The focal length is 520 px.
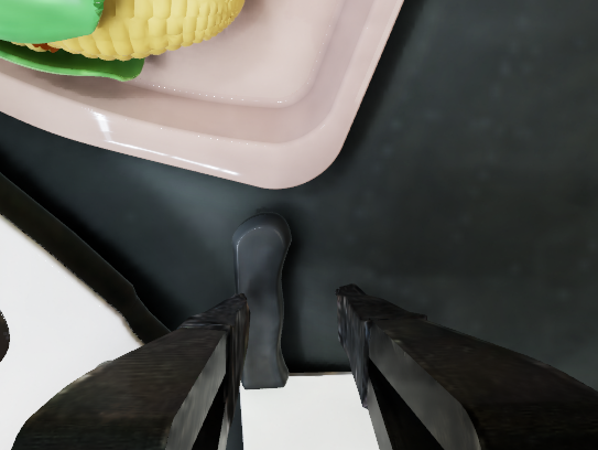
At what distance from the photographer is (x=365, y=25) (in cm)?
11.9

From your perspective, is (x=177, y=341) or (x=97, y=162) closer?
(x=177, y=341)

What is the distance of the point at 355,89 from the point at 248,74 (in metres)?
0.030

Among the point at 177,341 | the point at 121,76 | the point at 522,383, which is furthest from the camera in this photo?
the point at 121,76

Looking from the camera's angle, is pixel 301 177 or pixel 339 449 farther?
pixel 339 449

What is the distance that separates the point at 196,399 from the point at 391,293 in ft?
0.290

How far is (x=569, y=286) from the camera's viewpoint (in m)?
0.155

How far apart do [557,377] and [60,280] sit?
108 millimetres

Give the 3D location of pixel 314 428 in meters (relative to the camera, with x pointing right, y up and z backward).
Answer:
(0.005, -0.066, -0.173)

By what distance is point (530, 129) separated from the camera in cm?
13.9

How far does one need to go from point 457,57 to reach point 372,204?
4.4 cm

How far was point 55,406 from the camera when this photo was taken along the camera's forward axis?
7.2 centimetres

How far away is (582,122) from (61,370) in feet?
0.494

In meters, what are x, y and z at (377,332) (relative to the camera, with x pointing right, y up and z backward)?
(0.016, -0.022, -0.110)

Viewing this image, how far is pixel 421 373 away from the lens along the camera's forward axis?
0.282ft

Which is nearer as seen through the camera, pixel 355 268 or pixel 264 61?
pixel 264 61

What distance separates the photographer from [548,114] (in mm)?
138

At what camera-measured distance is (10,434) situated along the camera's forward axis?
0.147 metres

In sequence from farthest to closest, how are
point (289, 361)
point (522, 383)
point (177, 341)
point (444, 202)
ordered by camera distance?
point (289, 361)
point (444, 202)
point (177, 341)
point (522, 383)

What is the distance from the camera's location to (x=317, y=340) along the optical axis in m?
0.167

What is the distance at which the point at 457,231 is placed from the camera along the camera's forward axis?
0.151m

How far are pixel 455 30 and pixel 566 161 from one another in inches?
1.81

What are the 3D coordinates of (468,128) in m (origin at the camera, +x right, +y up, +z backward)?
(0.045, 0.026, -0.140)
